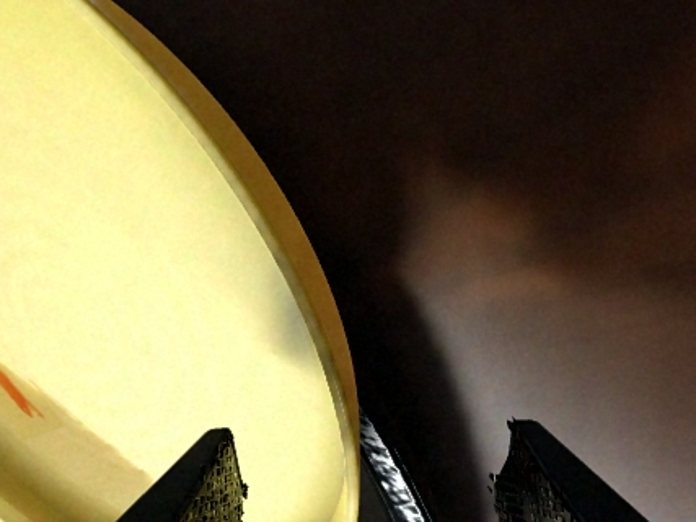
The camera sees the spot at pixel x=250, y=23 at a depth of 4.8 in.
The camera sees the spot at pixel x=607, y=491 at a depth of 2.5 in.
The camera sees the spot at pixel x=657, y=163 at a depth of 4.1 in.
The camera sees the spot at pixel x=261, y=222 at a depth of 2.8 in.
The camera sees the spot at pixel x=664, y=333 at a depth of 4.4 in.
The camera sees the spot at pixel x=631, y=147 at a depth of 4.1 in.
